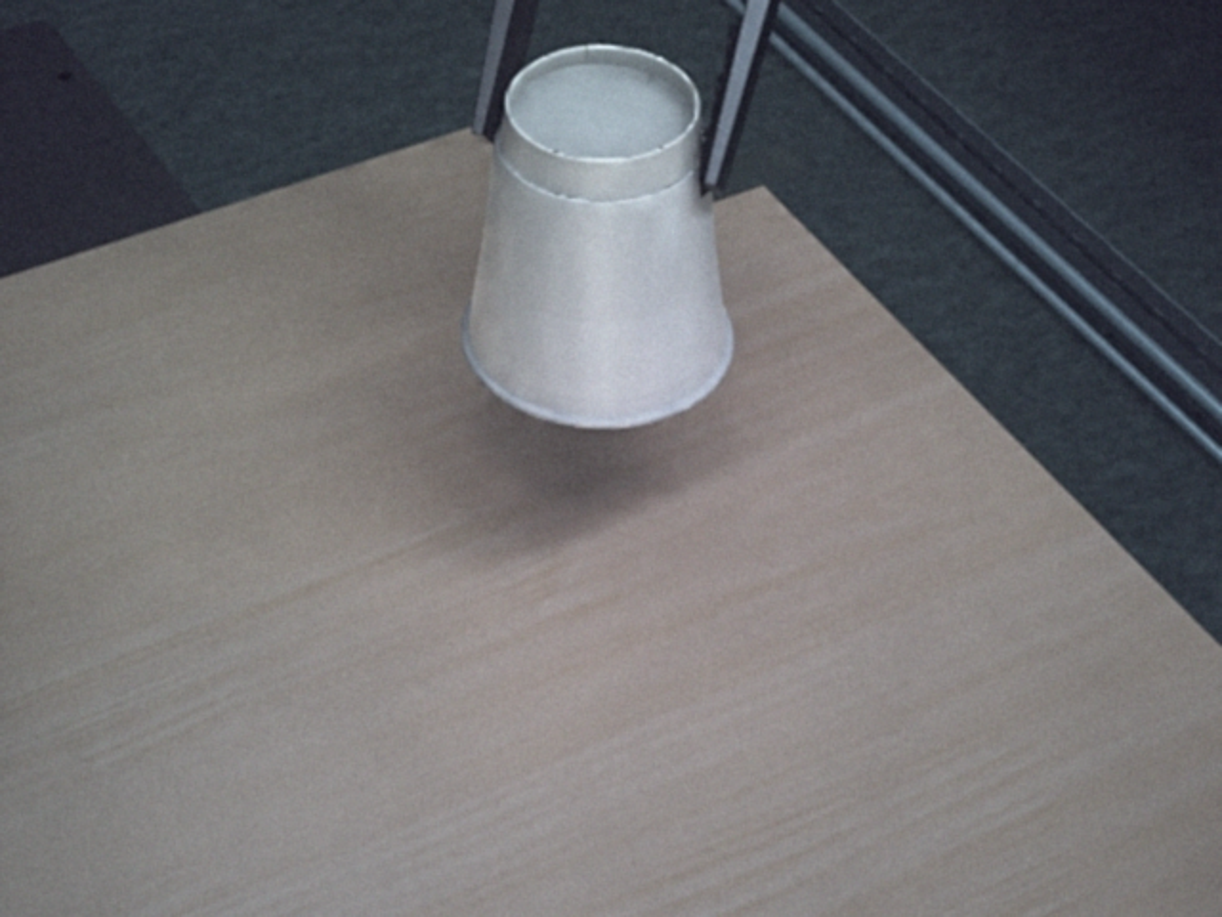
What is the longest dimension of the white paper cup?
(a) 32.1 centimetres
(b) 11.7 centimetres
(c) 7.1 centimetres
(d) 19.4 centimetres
b
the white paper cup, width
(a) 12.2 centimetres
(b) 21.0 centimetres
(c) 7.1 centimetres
c
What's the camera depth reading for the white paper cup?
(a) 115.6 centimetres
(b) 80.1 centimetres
b
